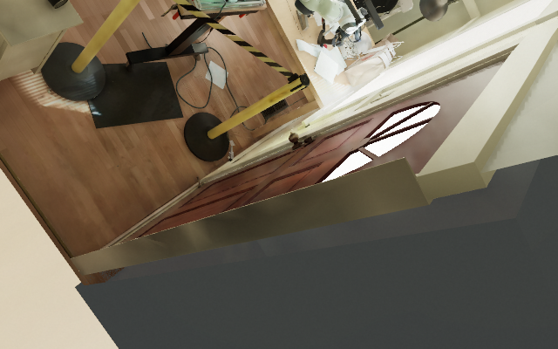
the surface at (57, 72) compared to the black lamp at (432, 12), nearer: the surface at (57, 72)
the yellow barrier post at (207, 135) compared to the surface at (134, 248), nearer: the surface at (134, 248)
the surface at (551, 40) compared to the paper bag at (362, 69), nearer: the surface at (551, 40)
